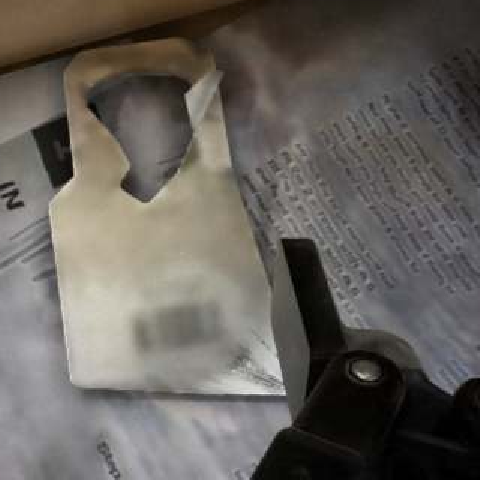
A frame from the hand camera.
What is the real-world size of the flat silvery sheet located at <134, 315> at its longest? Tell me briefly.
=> My estimate is 10.4 centimetres.
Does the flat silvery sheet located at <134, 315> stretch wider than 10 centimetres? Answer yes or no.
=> No
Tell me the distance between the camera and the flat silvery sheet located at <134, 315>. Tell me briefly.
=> About 24.1 centimetres.
